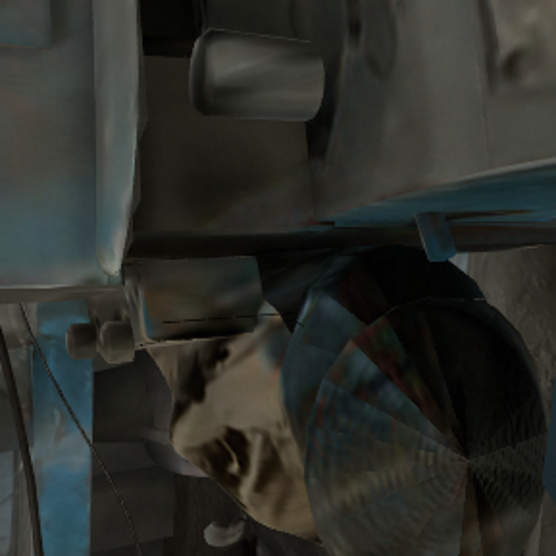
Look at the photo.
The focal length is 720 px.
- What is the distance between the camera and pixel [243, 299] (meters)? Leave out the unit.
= 0.201
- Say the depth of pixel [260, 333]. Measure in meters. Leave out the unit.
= 0.200
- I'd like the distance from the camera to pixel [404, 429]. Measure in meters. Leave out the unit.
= 0.182
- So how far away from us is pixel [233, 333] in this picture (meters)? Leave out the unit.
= 0.198
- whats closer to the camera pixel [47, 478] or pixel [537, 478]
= pixel [537, 478]
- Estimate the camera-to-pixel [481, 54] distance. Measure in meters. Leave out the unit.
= 0.141
